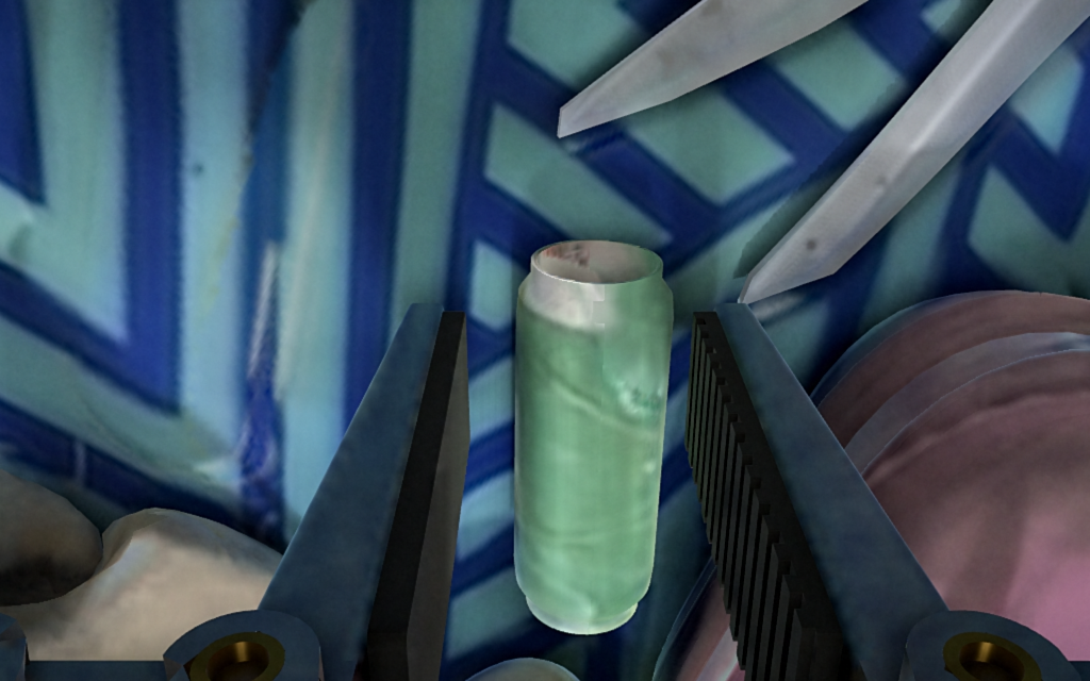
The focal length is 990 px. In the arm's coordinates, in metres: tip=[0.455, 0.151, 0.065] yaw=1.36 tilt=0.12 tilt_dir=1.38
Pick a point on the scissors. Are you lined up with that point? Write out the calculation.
Scissors: pixel (989, 75)
Where the gripper would land: (565, 341)
Error right in the picture ≈ 0.057 m
Error up in the picture ≈ 0.038 m
Picture right, in the arm's axes = (cos(yaw), sin(yaw)) = (cos(1.36), sin(1.36)) = (0.209, 0.978)
Picture up, in the arm's axes = (-sin(yaw), cos(yaw)) = (-0.978, 0.209)
Move = error right × picture right + error up × picture up = 0.057 × (0.209, 0.978) + 0.038 × (-0.978, 0.209) = (-0.025, 0.064) m
Goal = tip + move = (0.455, 0.151) + (-0.025, 0.064) = (0.430, 0.215) m
Distance to move = √((-0.025)² + 0.064²) = 0.069 m
Lined up (within 0.02 m)? 0.069 ≥ 0.02, so no
